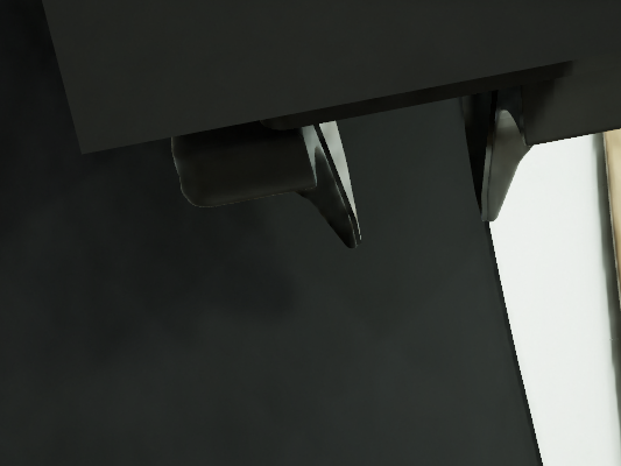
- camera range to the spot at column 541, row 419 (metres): 0.602
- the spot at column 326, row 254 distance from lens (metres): 0.628
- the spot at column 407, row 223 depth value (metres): 0.631
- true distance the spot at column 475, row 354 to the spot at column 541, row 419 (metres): 0.024
